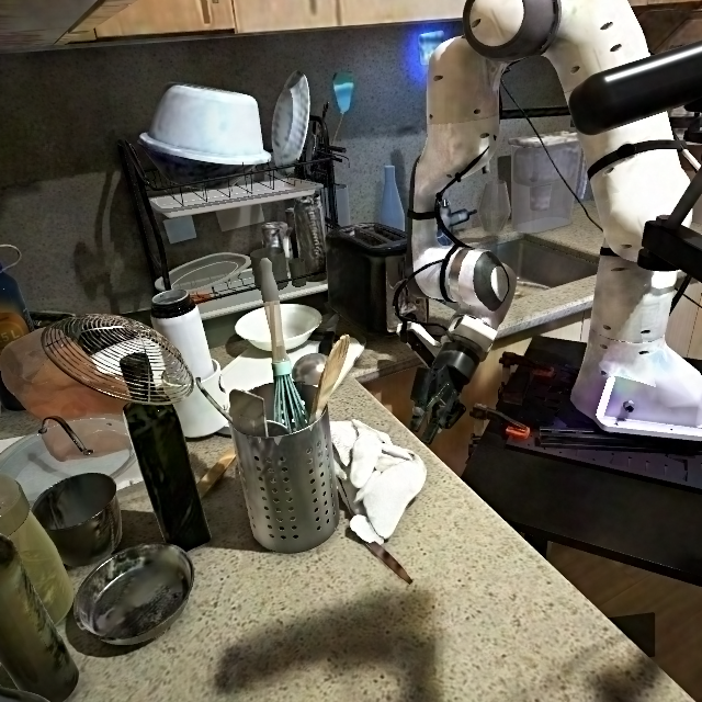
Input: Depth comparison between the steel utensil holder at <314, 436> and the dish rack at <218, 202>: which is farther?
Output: The dish rack.
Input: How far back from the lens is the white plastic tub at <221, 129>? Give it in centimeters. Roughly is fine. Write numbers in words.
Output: One hundred thirteen centimetres.
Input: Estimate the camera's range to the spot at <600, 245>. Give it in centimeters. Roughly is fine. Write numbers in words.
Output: One hundred sixty-two centimetres.
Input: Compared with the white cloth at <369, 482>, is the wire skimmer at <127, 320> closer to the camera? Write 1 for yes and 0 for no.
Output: 1
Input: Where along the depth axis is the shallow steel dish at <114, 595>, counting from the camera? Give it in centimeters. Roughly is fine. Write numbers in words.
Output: Sixty-seven centimetres.
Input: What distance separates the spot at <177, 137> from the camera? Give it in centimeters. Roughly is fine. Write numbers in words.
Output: One hundred twelve centimetres.
